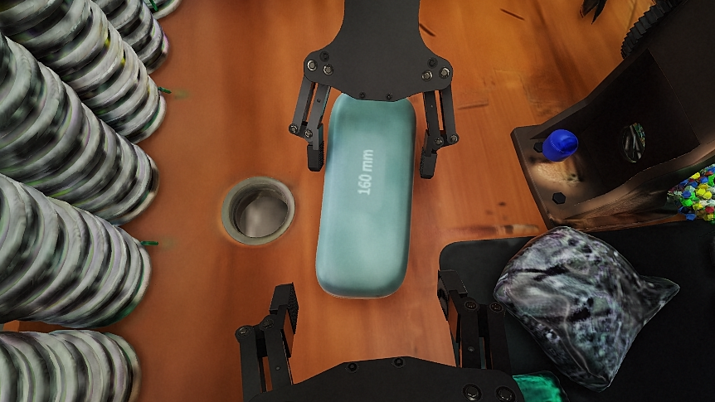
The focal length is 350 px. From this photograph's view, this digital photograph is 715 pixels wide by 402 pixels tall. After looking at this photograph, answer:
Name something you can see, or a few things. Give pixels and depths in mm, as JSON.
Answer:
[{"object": "thread snips", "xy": [590, 3], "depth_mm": 349}, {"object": "teal glasses case", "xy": [348, 234], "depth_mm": 223}]

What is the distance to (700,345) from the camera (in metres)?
0.231

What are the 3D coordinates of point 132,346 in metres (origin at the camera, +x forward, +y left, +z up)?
(0.230, 0.150, -0.097)

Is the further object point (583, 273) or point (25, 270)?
point (583, 273)

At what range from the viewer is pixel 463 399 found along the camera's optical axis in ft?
0.357

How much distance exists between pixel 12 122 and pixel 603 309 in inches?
13.15

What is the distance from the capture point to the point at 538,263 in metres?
0.230

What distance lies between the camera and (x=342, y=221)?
22.7cm

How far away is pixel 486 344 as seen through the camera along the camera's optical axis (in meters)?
0.148

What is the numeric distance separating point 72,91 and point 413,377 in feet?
0.787

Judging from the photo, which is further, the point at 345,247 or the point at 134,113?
the point at 134,113

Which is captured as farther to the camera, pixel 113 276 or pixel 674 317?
pixel 674 317

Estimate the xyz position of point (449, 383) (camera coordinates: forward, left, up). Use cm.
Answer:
(11.4, -3.0, -6.0)

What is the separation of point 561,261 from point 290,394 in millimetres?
197

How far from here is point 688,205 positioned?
10.37 inches

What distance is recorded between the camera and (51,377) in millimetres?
168

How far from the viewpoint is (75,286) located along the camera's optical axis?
0.632 ft

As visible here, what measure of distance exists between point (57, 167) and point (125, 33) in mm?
148
